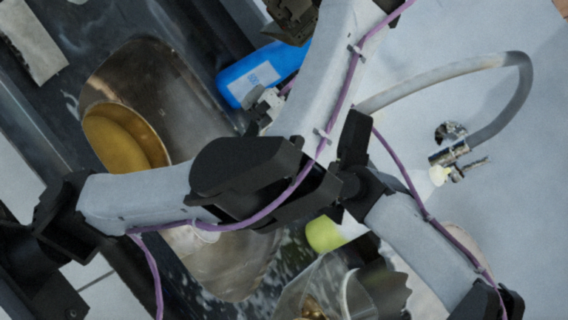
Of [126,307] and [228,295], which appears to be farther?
[228,295]

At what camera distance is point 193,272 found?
2.116m

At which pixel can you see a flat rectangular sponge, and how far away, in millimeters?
(42,64), 1731 millimeters

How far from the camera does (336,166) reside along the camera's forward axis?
4.211ft

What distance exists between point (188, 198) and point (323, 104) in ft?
0.546

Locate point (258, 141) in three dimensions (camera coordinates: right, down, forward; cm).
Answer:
(-2.5, -1.7, 126.0)

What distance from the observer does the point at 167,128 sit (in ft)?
6.925

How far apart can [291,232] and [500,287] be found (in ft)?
1.940

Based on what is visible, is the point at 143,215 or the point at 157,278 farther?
the point at 157,278

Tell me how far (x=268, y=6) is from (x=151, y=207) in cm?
27.6

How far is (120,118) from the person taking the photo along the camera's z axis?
203.2cm

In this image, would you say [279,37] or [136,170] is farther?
[136,170]

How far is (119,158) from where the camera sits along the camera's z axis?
2.002 meters

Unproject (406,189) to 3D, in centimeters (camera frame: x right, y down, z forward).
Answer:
(15.2, 3.6, 163.3)

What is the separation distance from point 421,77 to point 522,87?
0.270 meters

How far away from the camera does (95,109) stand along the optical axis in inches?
77.86

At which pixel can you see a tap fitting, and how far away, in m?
[456, 171], 2.105 m

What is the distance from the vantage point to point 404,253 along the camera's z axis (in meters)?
1.566

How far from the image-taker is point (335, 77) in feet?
4.221
